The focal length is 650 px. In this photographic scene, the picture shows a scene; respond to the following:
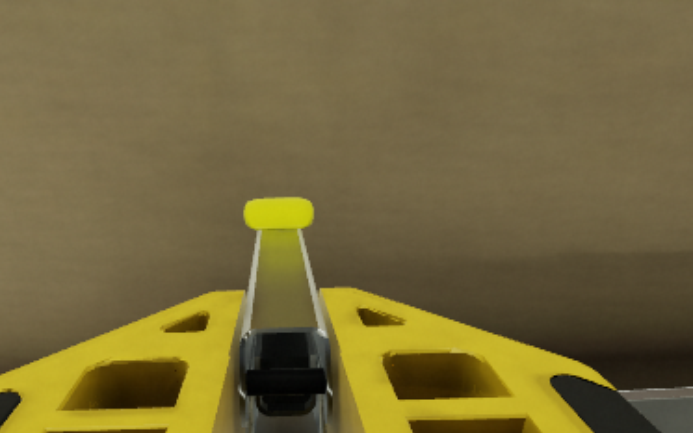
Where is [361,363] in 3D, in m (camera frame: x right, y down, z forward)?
(0.001, 0.015, 0.071)

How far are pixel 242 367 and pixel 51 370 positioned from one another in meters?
0.021

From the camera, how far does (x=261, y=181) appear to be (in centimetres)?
25.8

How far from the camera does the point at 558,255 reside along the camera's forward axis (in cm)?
30.5

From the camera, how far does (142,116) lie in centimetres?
23.1

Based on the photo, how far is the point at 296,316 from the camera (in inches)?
3.19

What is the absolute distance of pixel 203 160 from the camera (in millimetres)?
248

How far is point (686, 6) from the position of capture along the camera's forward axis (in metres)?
0.231

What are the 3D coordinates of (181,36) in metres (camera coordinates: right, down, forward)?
(-0.056, -0.061, 0.213)

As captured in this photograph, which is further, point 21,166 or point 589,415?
point 21,166

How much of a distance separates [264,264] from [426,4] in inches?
5.52

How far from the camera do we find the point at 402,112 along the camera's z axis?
245 millimetres

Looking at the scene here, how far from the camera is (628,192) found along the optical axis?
285mm

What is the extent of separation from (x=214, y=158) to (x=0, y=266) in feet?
0.359

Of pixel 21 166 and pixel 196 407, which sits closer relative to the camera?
pixel 196 407

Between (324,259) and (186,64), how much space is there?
11.0 cm

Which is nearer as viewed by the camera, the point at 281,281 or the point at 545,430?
the point at 545,430
